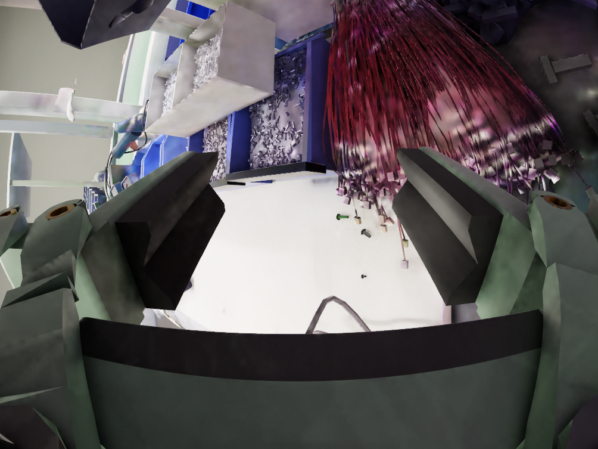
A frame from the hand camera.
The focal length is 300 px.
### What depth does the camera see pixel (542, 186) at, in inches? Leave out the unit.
6.6

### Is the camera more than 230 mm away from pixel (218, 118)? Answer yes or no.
Yes.

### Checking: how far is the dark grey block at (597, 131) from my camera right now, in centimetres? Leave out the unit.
13.3

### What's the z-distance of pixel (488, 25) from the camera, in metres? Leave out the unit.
0.170

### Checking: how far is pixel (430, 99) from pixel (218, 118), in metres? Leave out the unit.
0.251

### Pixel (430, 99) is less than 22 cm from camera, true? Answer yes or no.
Yes.

